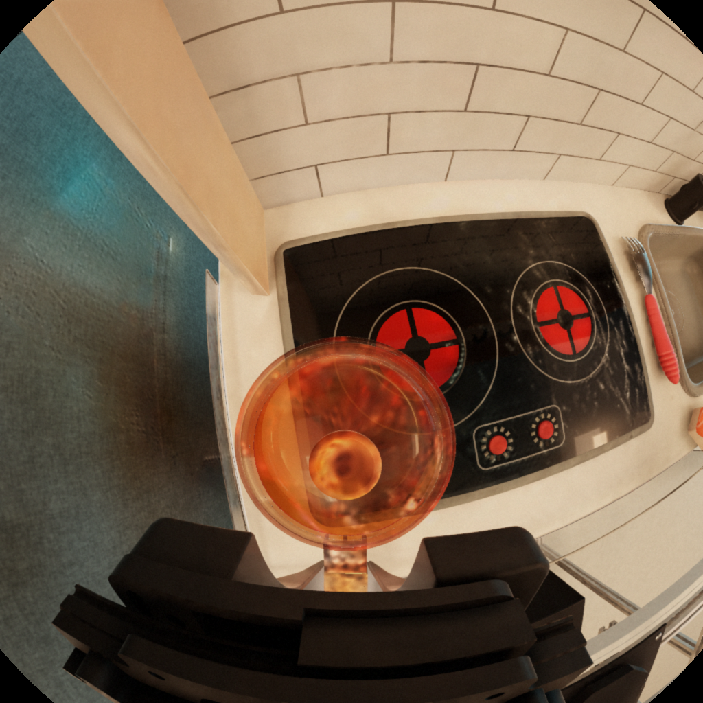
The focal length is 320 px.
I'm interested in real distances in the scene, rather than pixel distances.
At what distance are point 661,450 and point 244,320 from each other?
0.357 m

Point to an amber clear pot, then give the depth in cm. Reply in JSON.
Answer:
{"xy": [346, 562], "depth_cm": 11.6}

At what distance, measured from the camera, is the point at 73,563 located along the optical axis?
0.136m

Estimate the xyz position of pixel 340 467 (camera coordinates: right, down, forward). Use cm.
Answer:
(-0.4, 3.9, 10.1)

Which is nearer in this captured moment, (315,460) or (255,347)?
(315,460)

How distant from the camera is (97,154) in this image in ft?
0.733

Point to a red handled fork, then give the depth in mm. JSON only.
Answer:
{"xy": [669, 366], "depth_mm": 168}

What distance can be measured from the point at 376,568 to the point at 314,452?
0.063m

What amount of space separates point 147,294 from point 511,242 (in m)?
0.380

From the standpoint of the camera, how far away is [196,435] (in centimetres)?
37.2

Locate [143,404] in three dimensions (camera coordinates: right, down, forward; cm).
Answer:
(-22.2, 5.7, 28.6)

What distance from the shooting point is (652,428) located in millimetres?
174

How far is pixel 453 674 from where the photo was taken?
2.0cm

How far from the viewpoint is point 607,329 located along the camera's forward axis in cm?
18.8

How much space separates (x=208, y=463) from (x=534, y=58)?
0.519 meters

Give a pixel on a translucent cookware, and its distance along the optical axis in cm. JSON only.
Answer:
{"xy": [377, 465], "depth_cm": 9.6}

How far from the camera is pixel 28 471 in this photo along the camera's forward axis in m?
0.130

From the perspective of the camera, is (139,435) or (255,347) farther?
(139,435)

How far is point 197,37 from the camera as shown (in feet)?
0.258

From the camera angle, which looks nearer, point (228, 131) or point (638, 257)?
point (228, 131)
